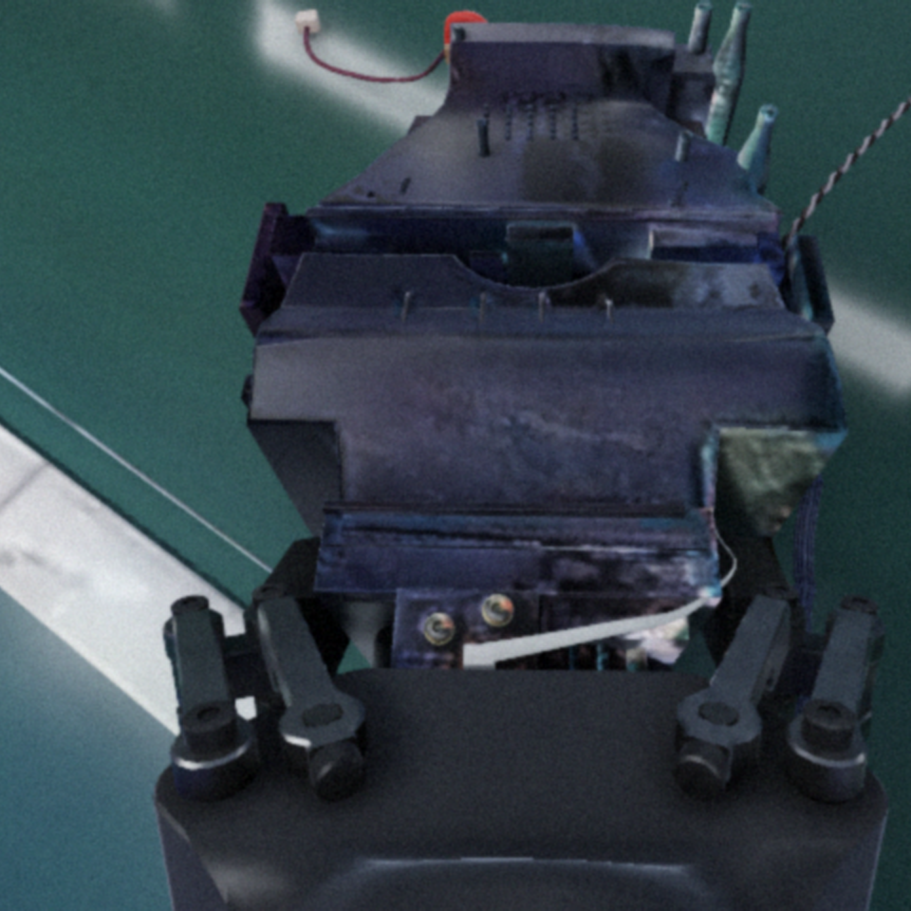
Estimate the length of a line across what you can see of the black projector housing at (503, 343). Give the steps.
Real size ≈ 12.6 cm
Edges: (252, 355), (831, 329)
Size in pixels = sqrt((831 - 252)^2 + (355 - 329)^2) = 580 px
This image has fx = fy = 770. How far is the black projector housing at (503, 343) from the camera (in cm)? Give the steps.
Distance = focal length * real size / size in pixels = 770 * 12.6 / 580 = 16.7 cm
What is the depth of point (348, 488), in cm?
16.5
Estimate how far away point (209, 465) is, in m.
0.307
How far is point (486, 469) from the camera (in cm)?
16.5
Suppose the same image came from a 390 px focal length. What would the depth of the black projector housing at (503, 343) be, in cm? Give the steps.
Distance = focal length * real size / size in pixels = 390 * 12.6 / 580 = 8.5 cm
